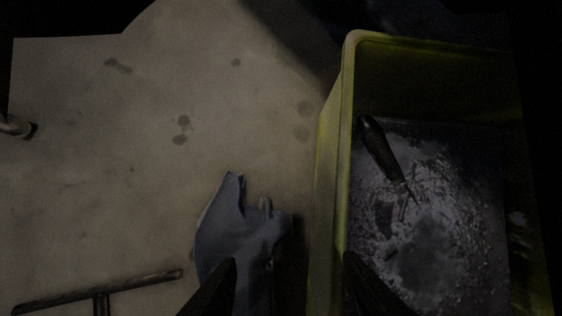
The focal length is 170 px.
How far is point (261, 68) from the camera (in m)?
0.33
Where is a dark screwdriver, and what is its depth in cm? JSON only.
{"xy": [378, 152], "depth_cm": 28.5}
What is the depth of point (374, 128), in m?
0.28
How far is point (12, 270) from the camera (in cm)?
25.8
